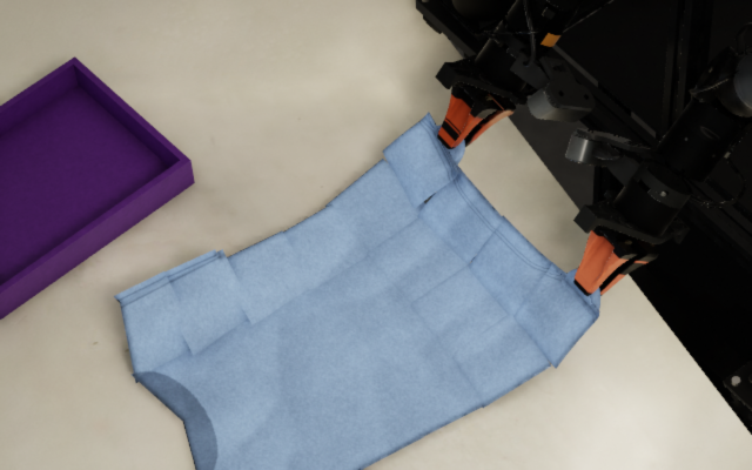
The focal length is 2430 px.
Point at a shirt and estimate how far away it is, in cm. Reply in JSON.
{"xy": [228, 347], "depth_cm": 245.3}
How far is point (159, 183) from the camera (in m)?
2.544
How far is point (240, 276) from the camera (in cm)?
248.3
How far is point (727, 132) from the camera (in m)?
2.296
